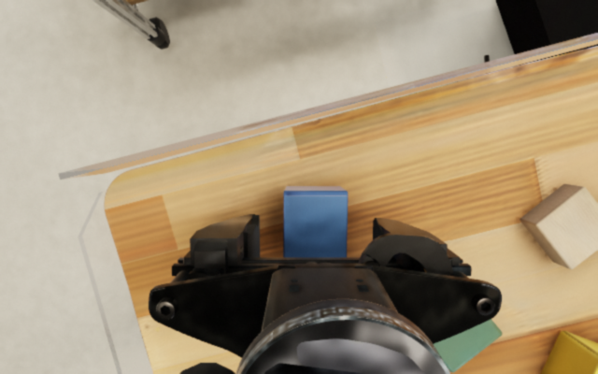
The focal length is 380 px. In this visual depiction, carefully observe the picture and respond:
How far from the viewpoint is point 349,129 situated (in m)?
0.196

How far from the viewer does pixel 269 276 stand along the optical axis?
0.360 feet

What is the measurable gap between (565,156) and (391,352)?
18.8 cm

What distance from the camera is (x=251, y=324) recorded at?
0.366ft

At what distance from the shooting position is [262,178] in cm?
19.9

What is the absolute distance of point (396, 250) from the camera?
0.118 metres

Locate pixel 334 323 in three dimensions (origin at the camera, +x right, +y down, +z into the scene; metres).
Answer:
(0.006, 0.022, 0.062)

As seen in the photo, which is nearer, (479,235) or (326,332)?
(326,332)

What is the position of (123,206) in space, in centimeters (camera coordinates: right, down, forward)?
(-9.2, 1.0, 20.0)

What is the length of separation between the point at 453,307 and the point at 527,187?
12.1cm

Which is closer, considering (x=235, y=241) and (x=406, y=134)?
(x=235, y=241)

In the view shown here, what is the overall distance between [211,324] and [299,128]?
0.370ft

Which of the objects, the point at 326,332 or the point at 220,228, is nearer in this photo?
the point at 326,332

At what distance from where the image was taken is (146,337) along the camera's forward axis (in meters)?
0.208

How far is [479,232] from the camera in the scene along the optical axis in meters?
0.202

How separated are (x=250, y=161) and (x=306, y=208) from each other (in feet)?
0.150

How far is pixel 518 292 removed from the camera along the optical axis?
8.08 inches
